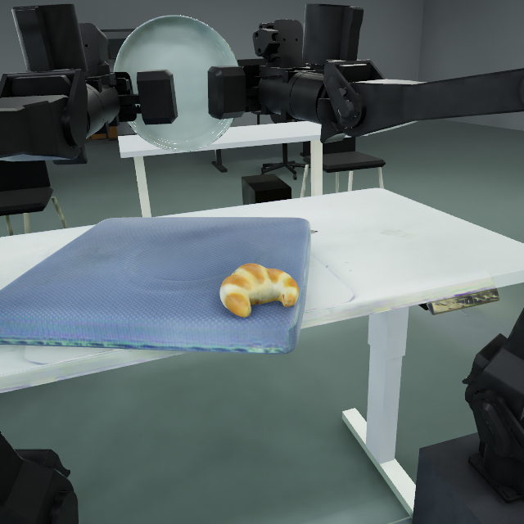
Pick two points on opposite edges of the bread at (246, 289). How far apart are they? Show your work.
True span ≈ 9.8 cm
Opposite edges: (220, 296), (293, 279)
Apparent span = √((293 - 220)² + (296 - 279)²) = 75 px
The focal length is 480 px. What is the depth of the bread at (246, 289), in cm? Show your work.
Depth = focal length · true span / apparent span = 480 · 9.8 / 75 = 62.7 cm
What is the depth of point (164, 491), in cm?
139.2
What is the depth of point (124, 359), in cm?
62.0
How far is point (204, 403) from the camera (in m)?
1.75
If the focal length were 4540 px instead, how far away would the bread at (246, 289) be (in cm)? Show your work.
Depth = focal length · true span / apparent span = 4540 · 9.8 / 75 = 593.2 cm
